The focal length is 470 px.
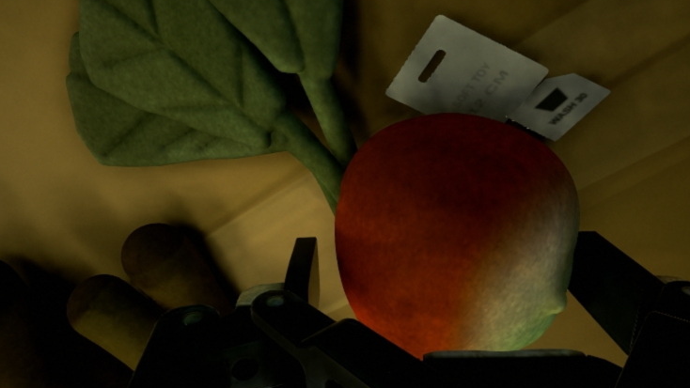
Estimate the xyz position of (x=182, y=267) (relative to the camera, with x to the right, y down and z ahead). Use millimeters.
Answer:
(-65, 29, 189)

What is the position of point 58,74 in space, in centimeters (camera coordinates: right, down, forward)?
(-10.4, -4.4, 17.3)

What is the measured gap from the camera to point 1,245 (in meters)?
0.21

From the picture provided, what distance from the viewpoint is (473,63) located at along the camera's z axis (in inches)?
6.37

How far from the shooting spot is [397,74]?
0.17 m

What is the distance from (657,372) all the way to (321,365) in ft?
0.19

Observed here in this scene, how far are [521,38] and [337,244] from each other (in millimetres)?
93

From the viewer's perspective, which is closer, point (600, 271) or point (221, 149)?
point (600, 271)

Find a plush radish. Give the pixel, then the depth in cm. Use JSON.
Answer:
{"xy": [493, 240], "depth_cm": 13.1}

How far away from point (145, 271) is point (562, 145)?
167 mm

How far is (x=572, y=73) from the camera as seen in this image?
0.545 feet

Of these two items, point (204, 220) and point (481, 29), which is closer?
point (481, 29)

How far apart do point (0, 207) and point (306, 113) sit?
141 mm

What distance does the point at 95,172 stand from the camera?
193 mm

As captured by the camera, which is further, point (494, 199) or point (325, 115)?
point (325, 115)

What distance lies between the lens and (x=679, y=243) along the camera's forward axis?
203 mm

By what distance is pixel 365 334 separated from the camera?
93mm

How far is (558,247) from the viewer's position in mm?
142
